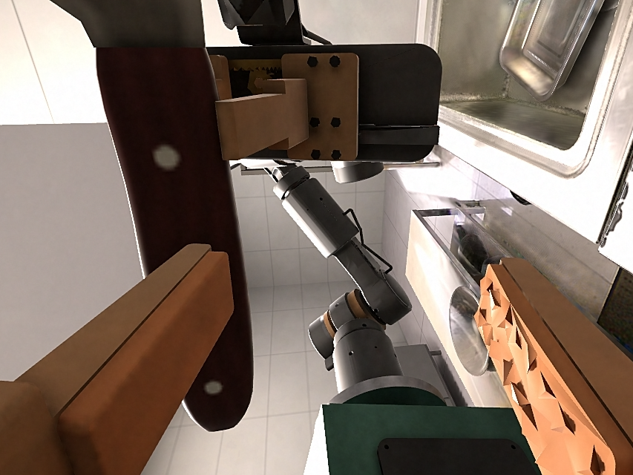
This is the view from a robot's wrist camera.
Looking at point 211,228 and the steel tray at 540,65, the camera sits closer to point 211,228.
Looking at point 188,99 and point 432,440, what sits nearer the lens is point 188,99.
The distance from the camera to point 536,413 is 1.6 inches.
The straight-line distance between the steel tray at 540,65 and point 536,413 is 31.3 inches.
From the lens, point 312,455 is about 15.1 inches away.
Seen from the camera, point 66,47 lies at a depth of 45.9 inches.
